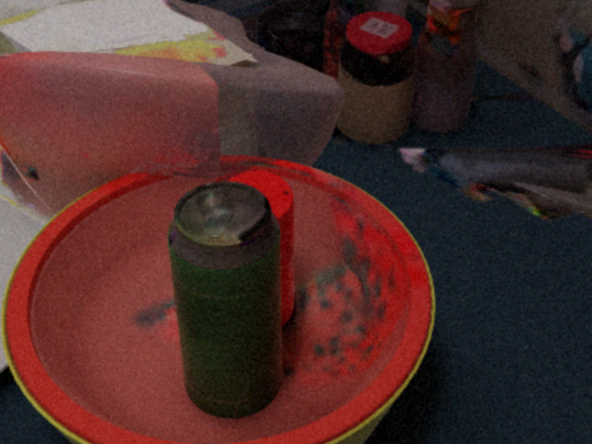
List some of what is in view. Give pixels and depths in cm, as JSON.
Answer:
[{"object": "green can", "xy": [233, 355], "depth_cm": 47.9}, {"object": "cylindrical container", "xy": [442, 50], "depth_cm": 73.5}, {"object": "jar", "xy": [380, 87], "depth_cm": 73.6}]

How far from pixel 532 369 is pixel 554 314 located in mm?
51

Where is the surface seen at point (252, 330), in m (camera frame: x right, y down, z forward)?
(-0.021, 0.053, 0.471)

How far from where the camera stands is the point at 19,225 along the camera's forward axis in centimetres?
68.2

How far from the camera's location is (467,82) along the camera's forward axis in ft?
2.484

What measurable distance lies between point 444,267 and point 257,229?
0.848 feet

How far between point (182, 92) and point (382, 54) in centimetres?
23.1

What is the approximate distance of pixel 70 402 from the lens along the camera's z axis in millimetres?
468

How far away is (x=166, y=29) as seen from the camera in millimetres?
659

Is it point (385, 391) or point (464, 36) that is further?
point (464, 36)

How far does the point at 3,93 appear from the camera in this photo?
0.560 meters

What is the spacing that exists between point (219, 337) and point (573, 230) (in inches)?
13.19

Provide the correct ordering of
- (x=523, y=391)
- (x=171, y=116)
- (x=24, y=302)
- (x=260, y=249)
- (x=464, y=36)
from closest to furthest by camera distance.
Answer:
(x=260, y=249) < (x=24, y=302) < (x=171, y=116) < (x=523, y=391) < (x=464, y=36)

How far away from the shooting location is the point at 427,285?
20.75 inches

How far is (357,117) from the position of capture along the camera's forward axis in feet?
2.493

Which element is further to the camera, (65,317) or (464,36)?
(464,36)

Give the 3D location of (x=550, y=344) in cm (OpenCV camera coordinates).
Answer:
(16.4, 7.9, 62.0)

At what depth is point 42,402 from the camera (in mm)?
470
